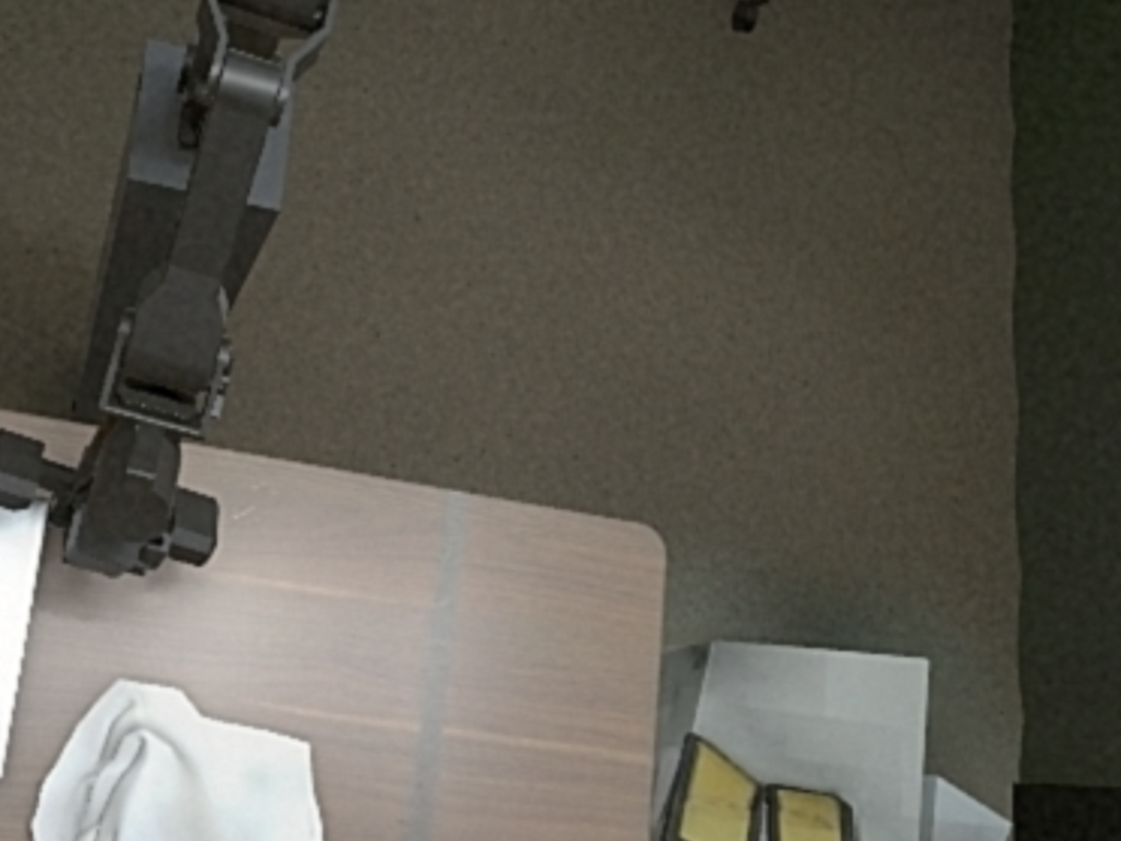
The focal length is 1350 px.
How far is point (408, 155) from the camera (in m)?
2.268
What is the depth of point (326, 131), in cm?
223.4
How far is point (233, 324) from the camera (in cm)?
212.6
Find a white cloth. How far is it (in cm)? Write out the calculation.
Position in the image: (149, 818)
Edge pixels: (36, 814), (309, 765)
Span in pixels = √((309 - 36)² + (814 - 765)²) = 277 px
Physical span ≈ 22.7 cm
Distance = focal length × physical span / span in pixels = 1350 × 22.7 / 277 = 110.6 cm
